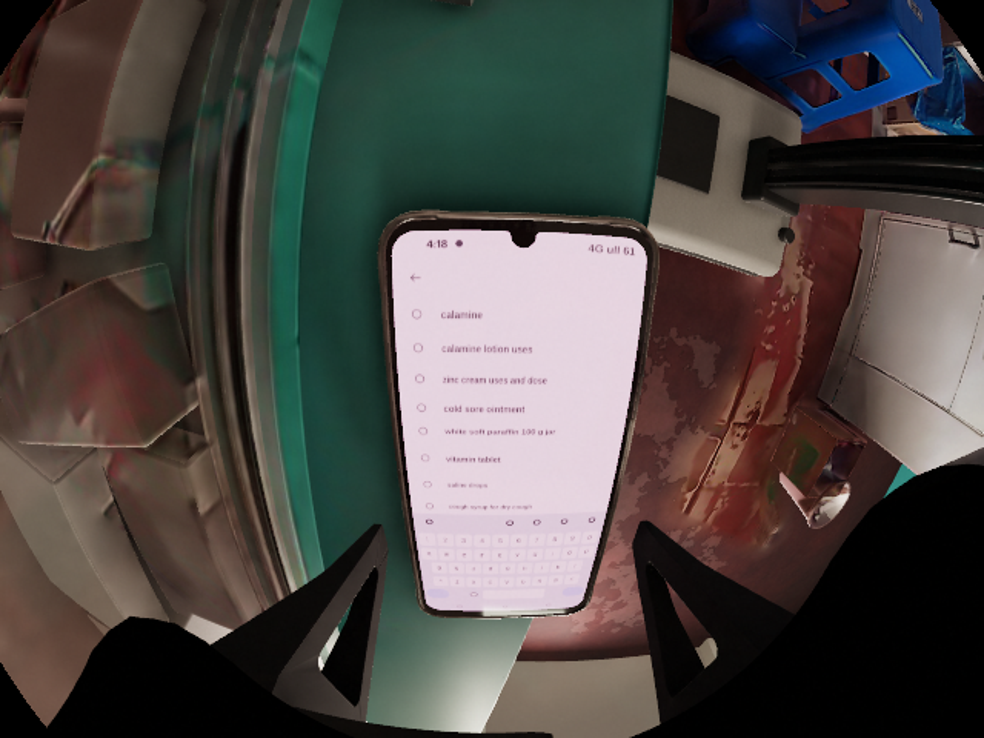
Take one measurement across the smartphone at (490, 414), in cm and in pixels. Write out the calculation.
True span ~ 7.6 cm
Opposite edges: (390, 414), (636, 414)
Span in the image = 636 - 390 = 246 px
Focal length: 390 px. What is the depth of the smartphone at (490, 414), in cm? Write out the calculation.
Depth = focal length * true span / span in the image = 390 * 7.6 / 246 = 12.0 cm
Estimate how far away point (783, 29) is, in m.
0.498
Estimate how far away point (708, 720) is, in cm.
1.0
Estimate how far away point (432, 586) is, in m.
0.146
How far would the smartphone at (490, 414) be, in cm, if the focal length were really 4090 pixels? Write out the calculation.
Depth = focal length * true span / span in the image = 4090 * 7.6 / 246 = 126.4 cm
